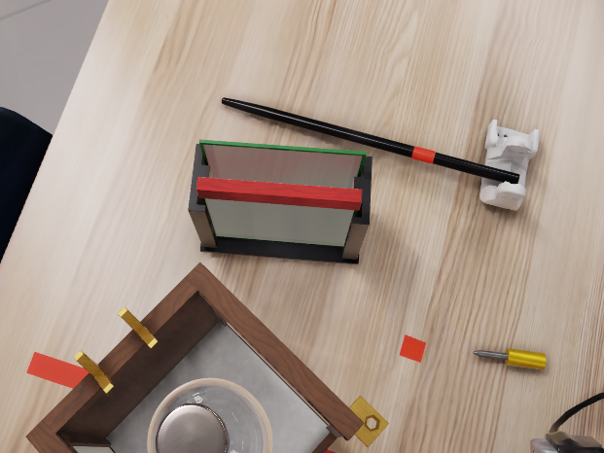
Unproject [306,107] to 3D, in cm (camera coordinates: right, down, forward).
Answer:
(0.4, -12.1, 82.9)

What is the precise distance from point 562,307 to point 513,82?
22.8 centimetres

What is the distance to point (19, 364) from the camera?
2.486 feet

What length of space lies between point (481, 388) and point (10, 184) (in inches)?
19.90

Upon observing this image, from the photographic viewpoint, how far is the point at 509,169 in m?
0.791

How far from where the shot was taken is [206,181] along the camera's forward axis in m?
0.630

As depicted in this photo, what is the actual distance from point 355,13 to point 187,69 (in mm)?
188

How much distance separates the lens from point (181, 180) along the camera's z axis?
80.6 centimetres

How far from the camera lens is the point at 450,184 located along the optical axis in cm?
81.1

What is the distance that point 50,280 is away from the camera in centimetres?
77.8

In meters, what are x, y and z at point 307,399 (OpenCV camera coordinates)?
(0.003, 0.103, 0.511)

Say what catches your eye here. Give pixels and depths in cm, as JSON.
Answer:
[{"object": "container", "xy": [199, 439], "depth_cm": 54.0}, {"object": "white holder", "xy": [503, 145], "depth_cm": 79.1}, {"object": "rack", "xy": [277, 249], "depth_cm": 78.5}]

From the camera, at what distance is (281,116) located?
0.809 metres

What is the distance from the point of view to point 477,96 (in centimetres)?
83.5

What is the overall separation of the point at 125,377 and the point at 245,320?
116mm
